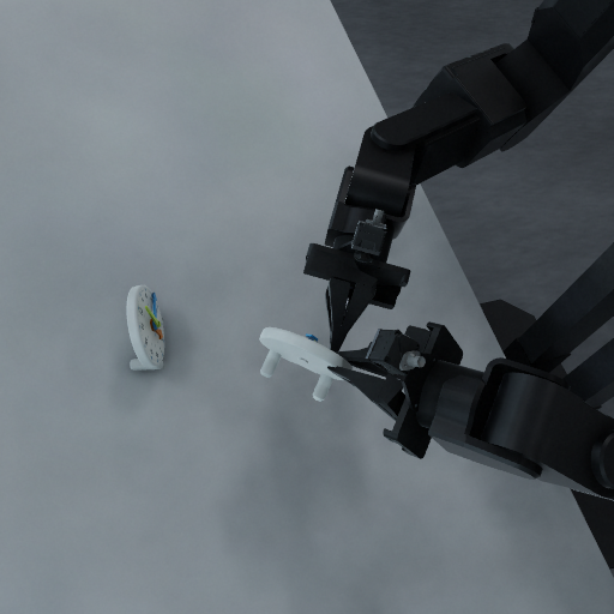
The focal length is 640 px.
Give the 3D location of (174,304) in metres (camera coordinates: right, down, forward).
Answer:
(-0.164, -0.004, 0.786)

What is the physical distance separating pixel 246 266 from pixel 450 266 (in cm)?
28.8

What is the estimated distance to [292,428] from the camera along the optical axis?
731 mm

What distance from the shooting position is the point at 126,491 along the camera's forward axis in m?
0.663

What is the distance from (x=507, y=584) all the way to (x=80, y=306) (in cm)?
57.7

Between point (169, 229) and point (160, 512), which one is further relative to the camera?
point (169, 229)

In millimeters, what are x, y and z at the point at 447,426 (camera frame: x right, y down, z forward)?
(106, 90, 480)

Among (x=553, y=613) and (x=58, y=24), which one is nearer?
(x=553, y=613)

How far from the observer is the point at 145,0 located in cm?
107.3

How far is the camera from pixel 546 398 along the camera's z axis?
0.458 m

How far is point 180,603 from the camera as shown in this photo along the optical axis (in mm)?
619

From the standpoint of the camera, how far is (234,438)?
0.713 metres

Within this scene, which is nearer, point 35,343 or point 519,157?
point 35,343

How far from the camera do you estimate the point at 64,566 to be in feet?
2.023

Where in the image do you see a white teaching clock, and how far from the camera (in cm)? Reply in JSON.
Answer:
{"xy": [283, 339], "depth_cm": 56.6}

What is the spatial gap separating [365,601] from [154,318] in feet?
1.218

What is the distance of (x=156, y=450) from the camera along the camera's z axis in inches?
27.18

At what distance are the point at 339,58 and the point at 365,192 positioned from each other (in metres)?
0.551
